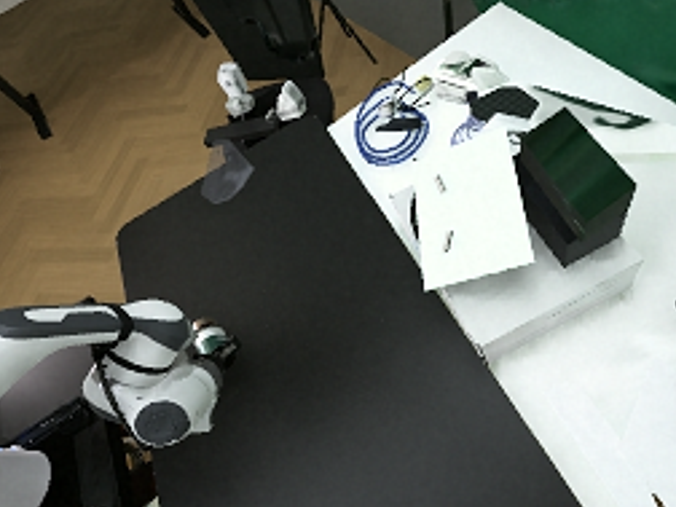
<question>Does the camera see the white box seen at [559, 293] from a shorter distance than the translucent flat sheet seen at [234, 167]? Reply YES or NO.</question>
<answer>YES</answer>
<question>From where this photo was taken, how far away is the white board seen at [473, 189]?</question>
<answer>approx. 85.1 cm</answer>
<question>In terms of distance to the camera, which is greater: the spot at [140, 430] or the spot at [406, 411]?</question>
<answer>the spot at [406, 411]</answer>
<question>Is the spot at [301, 387] at less than 42 cm from the camera? Reply YES or NO.</question>
<answer>NO</answer>
